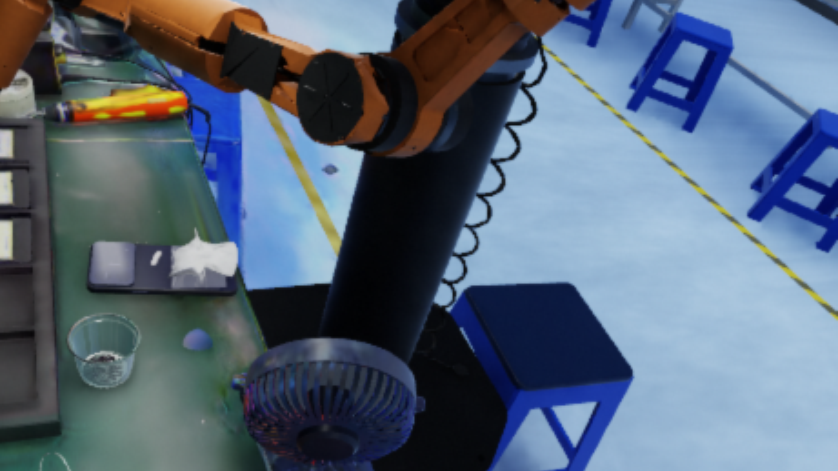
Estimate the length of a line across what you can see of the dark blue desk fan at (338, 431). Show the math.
Actual size ≈ 15.9 cm
Edges: (263, 463), (421, 398)
Size in pixels = √((421 - 263)² + (463 - 398)²) = 171 px
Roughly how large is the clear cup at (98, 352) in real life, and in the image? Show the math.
Actual size ≈ 7.3 cm
Edges: (89, 385), (111, 312)
Size in pixels = √((111 - 89)² + (385 - 312)²) = 76 px
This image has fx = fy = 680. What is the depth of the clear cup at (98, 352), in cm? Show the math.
Depth = focal length · actual size / size in pixels = 680 · 7.3 / 76 = 65.3 cm
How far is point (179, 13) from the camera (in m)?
0.475
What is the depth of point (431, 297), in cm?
97.9
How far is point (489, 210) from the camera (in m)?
0.987
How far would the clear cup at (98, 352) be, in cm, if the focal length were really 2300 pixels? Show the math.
Depth = focal length · actual size / size in pixels = 2300 · 7.3 / 76 = 220.9 cm
